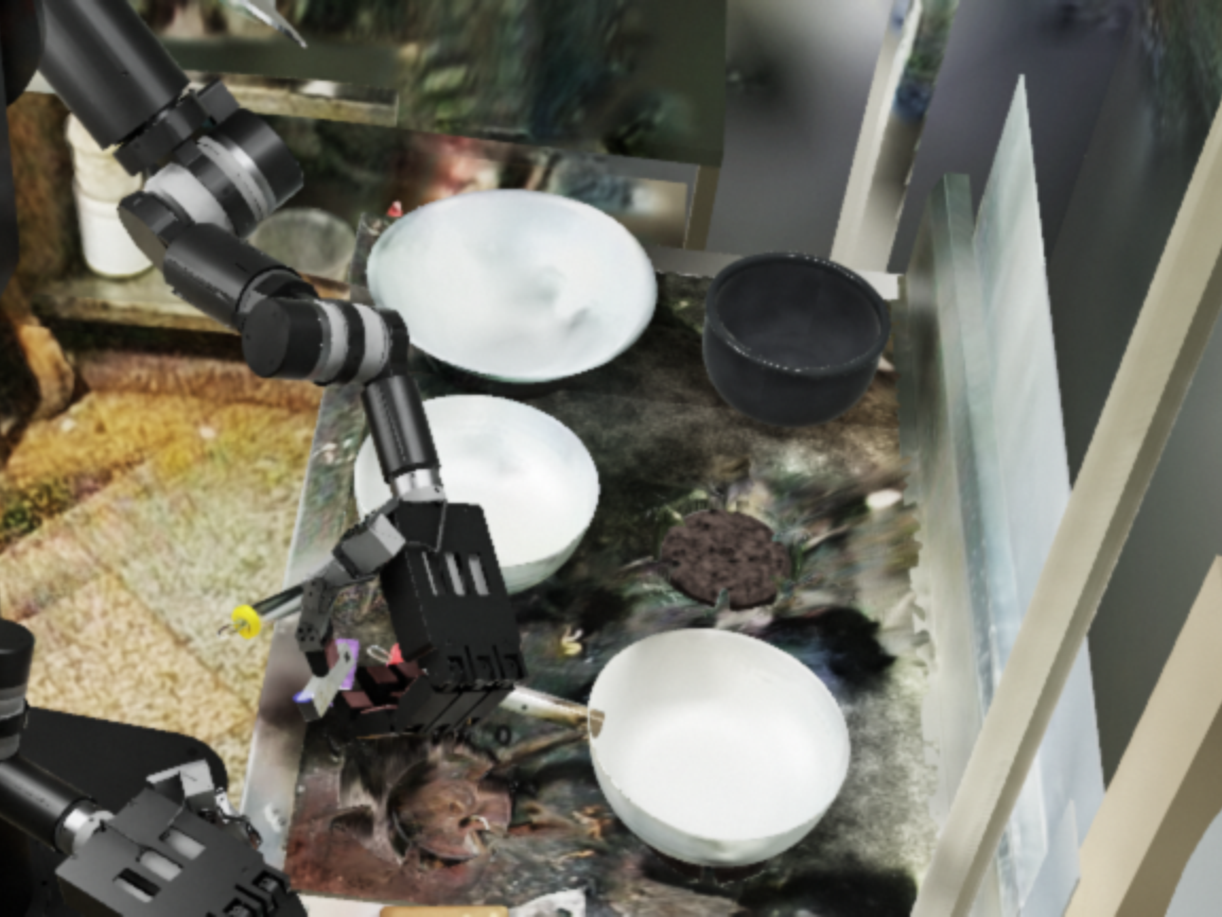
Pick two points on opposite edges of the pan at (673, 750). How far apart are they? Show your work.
Actual size: about 25.5 cm
Opposite edges: (618, 653), (808, 832)
Apparent size = sqrt((808 - 618)^2 + (832 - 653)^2) = 261 px
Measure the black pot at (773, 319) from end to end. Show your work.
Actual size: about 19.9 cm
Opposite edges: (706, 311), (878, 368)
Apparent size = sqrt((878 - 706)^2 + (368 - 311)^2) = 181 px
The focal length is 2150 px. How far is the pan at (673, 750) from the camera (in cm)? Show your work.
Distance from the camera = focal length * actual size / apparent size = 2150 * 25.5 / 261 = 210.1 cm
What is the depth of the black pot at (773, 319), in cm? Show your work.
Distance from the camera = focal length * actual size / apparent size = 2150 * 19.9 / 181 = 236.4 cm
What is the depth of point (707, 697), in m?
2.099
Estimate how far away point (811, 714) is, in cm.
205.3
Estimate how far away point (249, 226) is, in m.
2.048
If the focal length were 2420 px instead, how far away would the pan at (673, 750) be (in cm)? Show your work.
Distance from the camera = focal length * actual size / apparent size = 2420 * 25.5 / 261 = 236.4 cm
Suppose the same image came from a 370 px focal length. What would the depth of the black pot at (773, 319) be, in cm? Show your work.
Distance from the camera = focal length * actual size / apparent size = 370 * 19.9 / 181 = 40.7 cm
